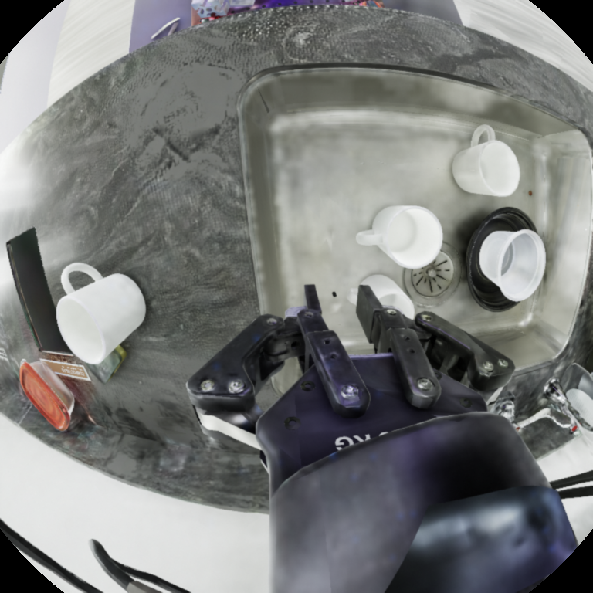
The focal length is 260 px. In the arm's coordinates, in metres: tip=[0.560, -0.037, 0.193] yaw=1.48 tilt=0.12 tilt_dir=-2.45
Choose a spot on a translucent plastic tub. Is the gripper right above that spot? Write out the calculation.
Translucent plastic tub: pixel (521, 255)
Spot straight below the gripper: (322, 242)
Offset right in the picture ≈ 0.370 m
Offset up in the picture ≈ 0.012 m, after correcting for the viewing angle (in raw pixels, the point is below the landing spot)
Picture right, in the arm's axes = (cos(yaw), sin(yaw)) = (cos(1.48), sin(1.48)) = (0.091, 0.996)
Picture up, in the arm's axes = (-sin(yaw), cos(yaw)) = (-0.996, 0.091)
Move = offset right × picture right + offset up × picture up = 0.370 × (0.091, 0.996) + 0.012 × (-0.996, 0.091) = (0.022, 0.370) m
Goal = tip + move = (0.560, -0.037) + (0.022, 0.370) = (0.582, 0.333) m
Length of the move = √(0.022² + 0.370²) = 0.371 m
Lined up (within 0.02 m)? 0.371 ≥ 0.02, so no
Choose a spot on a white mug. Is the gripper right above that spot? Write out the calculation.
White mug: pixel (88, 323)
Spot straight below the gripper: (322, 242)
Offset right in the picture ≈ -0.283 m
Offset up in the picture ≈ -0.058 m
Picture right, in the arm's axes = (cos(yaw), sin(yaw)) = (cos(1.48), sin(1.48)) = (0.091, 0.996)
Picture up, in the arm's axes = (-sin(yaw), cos(yaw)) = (-0.996, 0.091)
Move = offset right × picture right + offset up × picture up = -0.283 × (0.091, 0.996) + (-0.058) × (-0.996, 0.091) = (0.032, -0.287) m
Goal = tip + move = (0.560, -0.037) + (0.032, -0.287) = (0.592, -0.324) m
Length of the move = √(0.032² + (-0.287)²) = 0.289 m
Lined up (within 0.02 m)? 0.289 ≥ 0.02, so no
